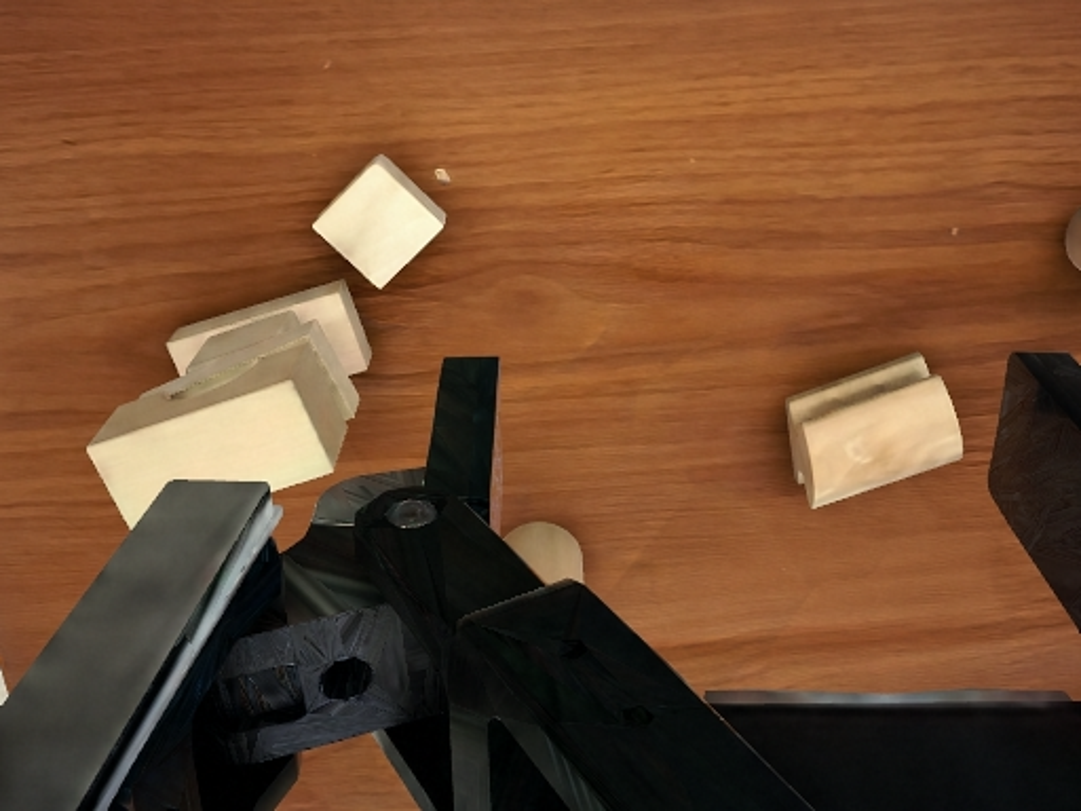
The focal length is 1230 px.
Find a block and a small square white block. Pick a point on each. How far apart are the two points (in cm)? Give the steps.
Block: pixel (222, 349), depth ≈ 37.6 cm
Small square white block: pixel (381, 218), depth ≈ 38.2 cm
Gap in the image plane ≈ 6.3 cm
Depth gap = 38.2 − 37.6 = 0.6 cm
Distance = √(gap in the image plane² + depth gap²) = √(6.3² + 0.6²) = 6.3 cm
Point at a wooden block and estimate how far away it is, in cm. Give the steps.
Location: (837, 436)
Edge pixels: (791, 455), (951, 401)
Apparent span = √((951 − 791)² + (455 − 401)²) = 169 px
Physical span ≈ 5.6 cm
Distance from the camera = focal length × physical span ÷ apparent span = 1230 × 5.6 ÷ 169 = 40.8 cm
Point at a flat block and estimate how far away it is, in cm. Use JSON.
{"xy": [347, 393], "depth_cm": 36.3}
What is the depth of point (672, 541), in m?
0.445
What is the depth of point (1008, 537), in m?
0.445
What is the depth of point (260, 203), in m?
0.396
